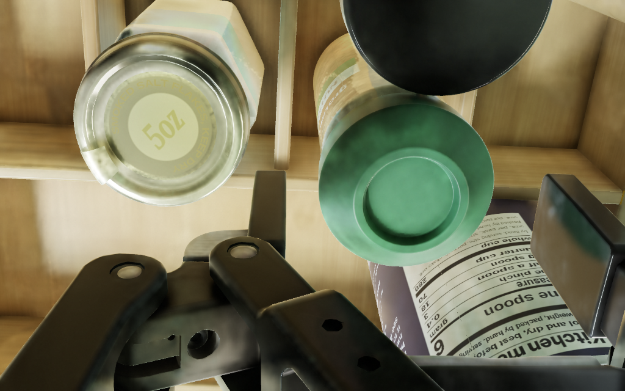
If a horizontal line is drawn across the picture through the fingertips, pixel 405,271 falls below it.
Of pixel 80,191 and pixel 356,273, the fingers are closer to pixel 356,273.
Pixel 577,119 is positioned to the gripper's right.
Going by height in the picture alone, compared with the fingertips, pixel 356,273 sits lower.
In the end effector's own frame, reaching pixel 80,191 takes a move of 11.6 cm left, 4.7 cm down and 11.1 cm forward.
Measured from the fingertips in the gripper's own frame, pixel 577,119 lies 8.9 cm right, 1.7 cm down and 10.8 cm forward.
